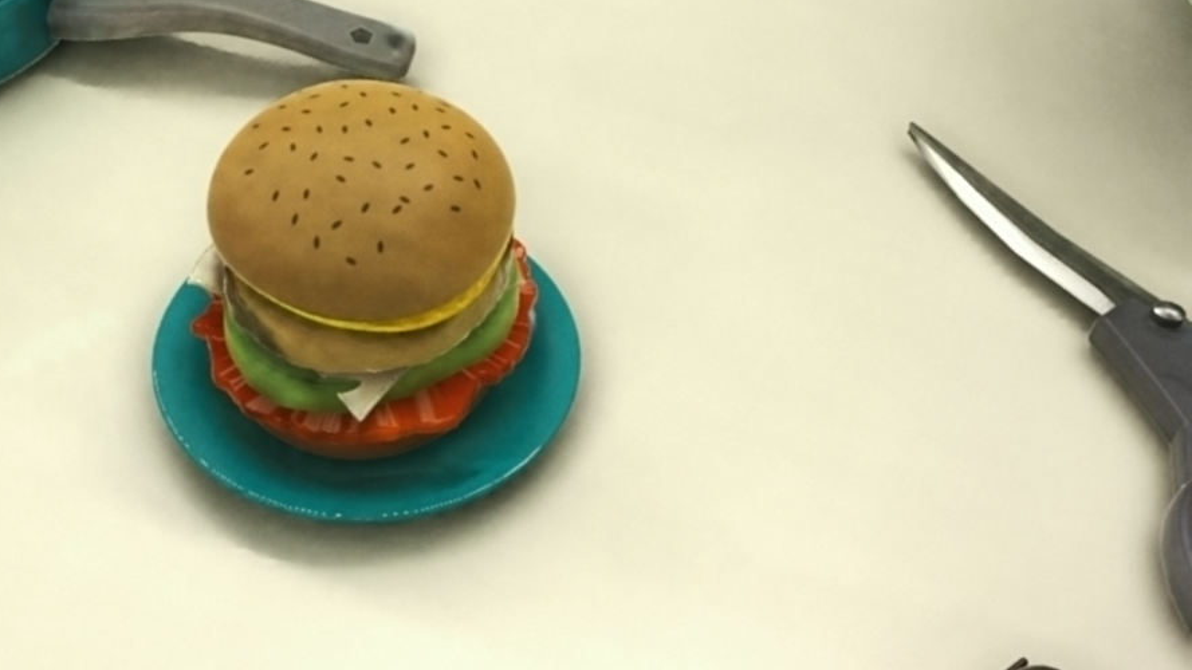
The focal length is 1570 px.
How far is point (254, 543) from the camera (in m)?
0.344
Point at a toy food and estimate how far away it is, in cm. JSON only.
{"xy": [423, 408], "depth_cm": 34.2}
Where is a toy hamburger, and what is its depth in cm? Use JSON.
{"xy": [376, 200], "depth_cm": 31.2}
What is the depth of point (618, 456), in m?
0.363
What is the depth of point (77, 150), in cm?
42.2
